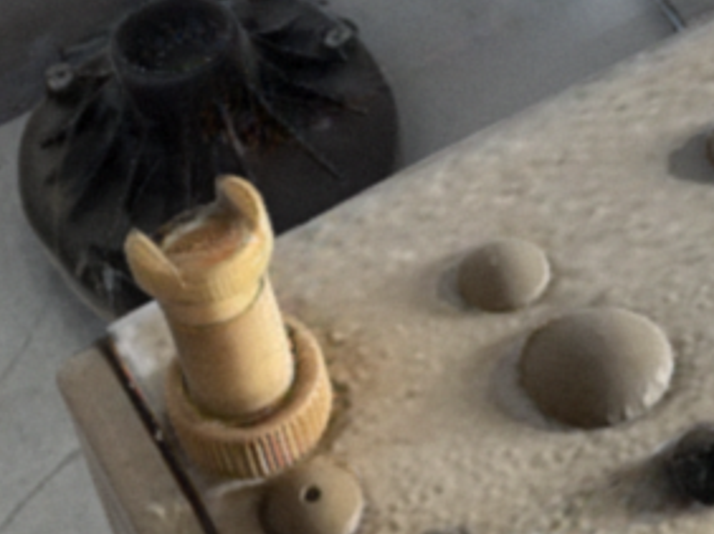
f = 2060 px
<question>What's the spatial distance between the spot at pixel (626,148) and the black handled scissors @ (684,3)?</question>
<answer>My estimate is 326 mm.</answer>
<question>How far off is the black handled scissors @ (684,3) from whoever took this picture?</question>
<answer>Looks like 585 mm.</answer>
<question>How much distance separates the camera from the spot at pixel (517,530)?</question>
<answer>It's roughly 234 mm from the lens.</answer>
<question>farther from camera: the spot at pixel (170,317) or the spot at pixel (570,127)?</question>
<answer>The spot at pixel (570,127).</answer>
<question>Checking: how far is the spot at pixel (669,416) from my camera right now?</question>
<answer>Around 241 mm.</answer>
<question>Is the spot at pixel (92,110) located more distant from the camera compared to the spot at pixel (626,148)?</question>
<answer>Yes</answer>
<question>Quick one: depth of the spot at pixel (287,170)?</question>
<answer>Approximately 540 mm.</answer>
